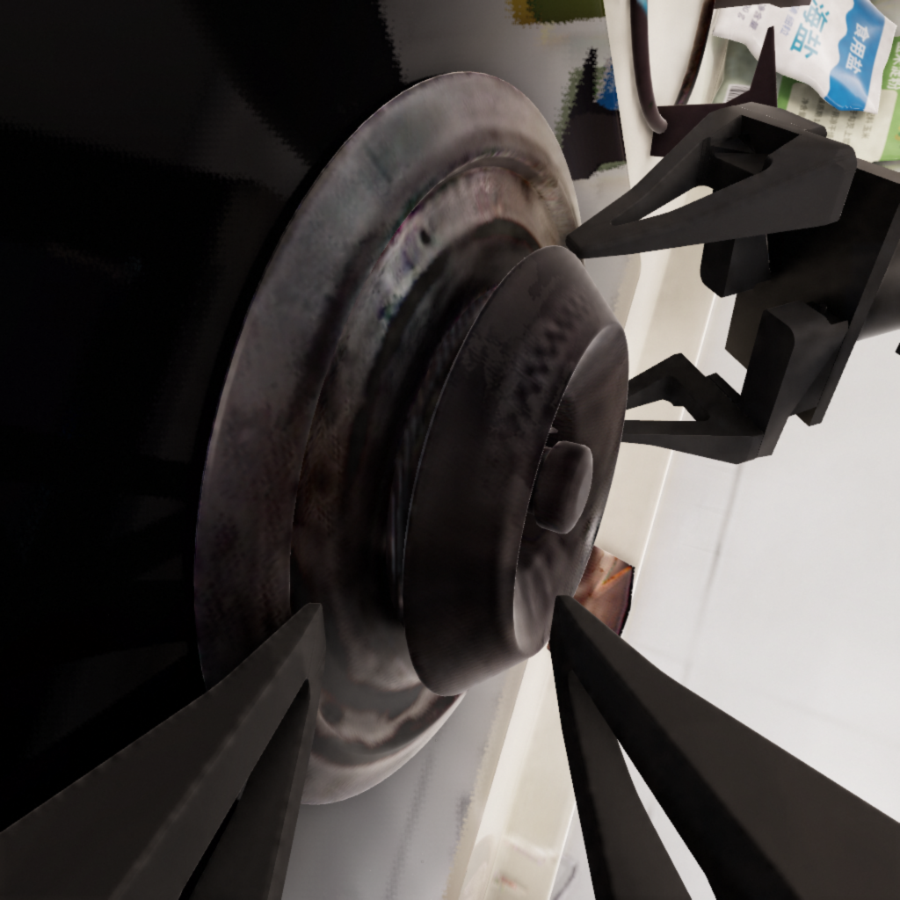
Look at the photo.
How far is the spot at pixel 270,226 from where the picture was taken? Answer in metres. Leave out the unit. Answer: 0.083
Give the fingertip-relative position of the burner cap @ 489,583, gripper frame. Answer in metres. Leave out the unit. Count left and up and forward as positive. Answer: [-0.012, 0.004, 0.008]
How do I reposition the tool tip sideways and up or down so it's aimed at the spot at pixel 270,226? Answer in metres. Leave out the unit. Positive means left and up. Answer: [0.026, 0.078]
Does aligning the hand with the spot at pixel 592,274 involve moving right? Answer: Yep
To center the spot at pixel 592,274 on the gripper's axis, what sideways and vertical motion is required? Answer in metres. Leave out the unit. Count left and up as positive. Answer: [-0.074, 0.050]
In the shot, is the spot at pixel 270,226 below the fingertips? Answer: Nope
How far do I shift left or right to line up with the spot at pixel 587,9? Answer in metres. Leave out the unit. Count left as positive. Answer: -0.051
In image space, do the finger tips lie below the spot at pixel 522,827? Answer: Nope
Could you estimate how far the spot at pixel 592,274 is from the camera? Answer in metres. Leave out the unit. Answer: 0.245
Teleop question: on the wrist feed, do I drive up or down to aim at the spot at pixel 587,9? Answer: up
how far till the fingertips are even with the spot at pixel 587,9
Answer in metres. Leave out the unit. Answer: 0.131
